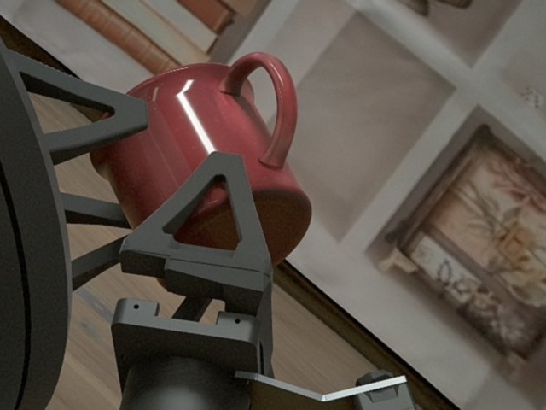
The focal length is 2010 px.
Give the depth of pixel (x=273, y=385) relative to the camera. In centimetres, please. Leave out the unit.
89
So how far away from us is pixel (x=95, y=78) in this picture in centimetres? Leave out the unit.
154
Check whether the distance from the camera to pixel (x=493, y=287) exceeds 95 centimeters.
yes
Give me the range from the camera to pixel (x=469, y=371). In centimetres, please. Leave out the unit.
145
Is pixel (x=107, y=11) in excess of 400 centimeters from the lens?
no
Distance between pixel (x=493, y=122) and pixel (x=469, y=371) please
In centimetres, please. Leave out the unit.
18
